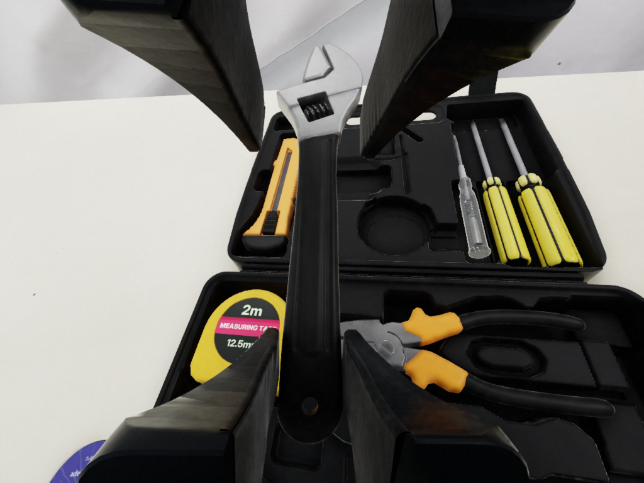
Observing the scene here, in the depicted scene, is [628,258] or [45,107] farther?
[45,107]

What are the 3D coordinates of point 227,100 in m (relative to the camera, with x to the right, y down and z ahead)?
(-0.027, -0.040, 0.080)

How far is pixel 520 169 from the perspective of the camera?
245 millimetres

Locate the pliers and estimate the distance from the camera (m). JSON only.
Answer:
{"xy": [432, 367], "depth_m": 0.152}

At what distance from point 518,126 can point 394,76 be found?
284mm

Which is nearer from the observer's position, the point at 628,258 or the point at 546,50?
the point at 628,258

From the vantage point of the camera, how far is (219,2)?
63 mm

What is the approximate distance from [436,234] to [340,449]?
0.158m

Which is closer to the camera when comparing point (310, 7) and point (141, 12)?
point (141, 12)

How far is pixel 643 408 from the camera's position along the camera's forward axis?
0.143 m

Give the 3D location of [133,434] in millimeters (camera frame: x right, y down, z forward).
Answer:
(-31, 32, 46)

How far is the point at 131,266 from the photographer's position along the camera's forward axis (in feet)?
0.874

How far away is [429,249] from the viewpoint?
0.700ft

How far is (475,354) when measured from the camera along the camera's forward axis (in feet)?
0.527

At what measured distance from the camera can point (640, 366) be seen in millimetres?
147

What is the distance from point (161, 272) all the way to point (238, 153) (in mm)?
177

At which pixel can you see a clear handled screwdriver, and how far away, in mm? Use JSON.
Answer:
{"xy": [473, 212], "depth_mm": 214}

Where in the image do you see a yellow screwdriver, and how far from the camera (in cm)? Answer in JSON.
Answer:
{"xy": [536, 197], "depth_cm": 21.6}

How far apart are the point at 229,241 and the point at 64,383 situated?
157 millimetres

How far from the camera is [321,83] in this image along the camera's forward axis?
5.85 inches

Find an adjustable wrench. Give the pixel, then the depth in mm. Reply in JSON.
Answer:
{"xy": [317, 132], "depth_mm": 140}
